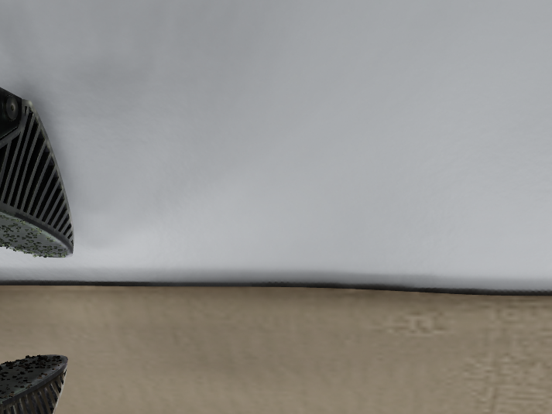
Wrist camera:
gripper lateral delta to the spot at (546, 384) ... right 5.4 in
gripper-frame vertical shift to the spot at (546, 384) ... down 0.9 in
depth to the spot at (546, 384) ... 8.5 in
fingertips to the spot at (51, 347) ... 1.4 in
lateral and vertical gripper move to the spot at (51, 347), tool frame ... left 0.5 in, then down 0.5 in
